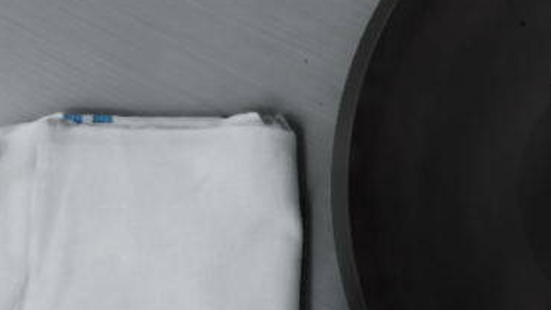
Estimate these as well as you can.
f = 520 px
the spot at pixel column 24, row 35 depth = 29.4 centimeters
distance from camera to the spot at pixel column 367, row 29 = 21.0 centimeters
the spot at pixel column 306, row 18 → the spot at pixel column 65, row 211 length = 15.6 centimeters
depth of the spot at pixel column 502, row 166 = 25.0 centimeters
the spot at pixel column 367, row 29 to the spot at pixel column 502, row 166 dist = 10.0 centimeters
